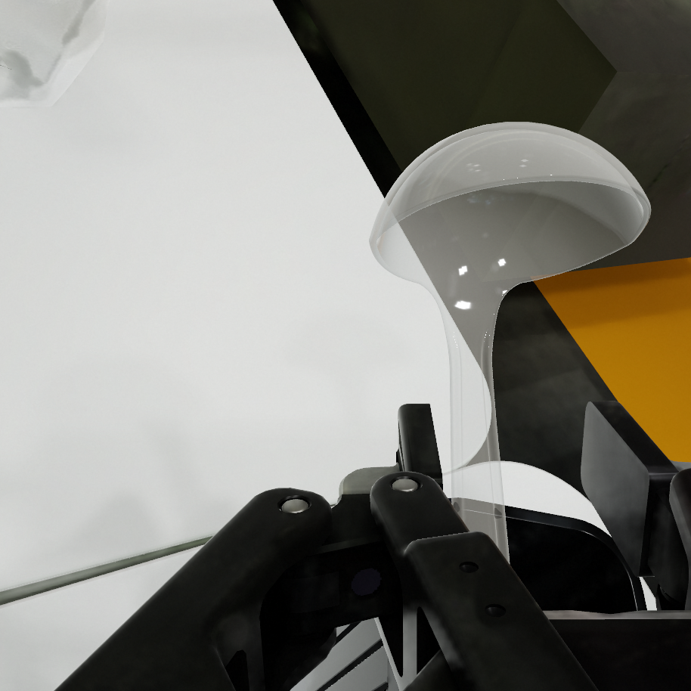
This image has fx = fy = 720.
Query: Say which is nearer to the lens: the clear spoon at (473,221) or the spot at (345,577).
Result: the spot at (345,577)
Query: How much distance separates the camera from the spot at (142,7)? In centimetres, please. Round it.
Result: 47 cm
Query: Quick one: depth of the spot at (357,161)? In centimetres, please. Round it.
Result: 44 cm
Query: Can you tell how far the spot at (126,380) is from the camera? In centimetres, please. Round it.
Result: 30 cm
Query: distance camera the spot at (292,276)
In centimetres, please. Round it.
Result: 36 cm
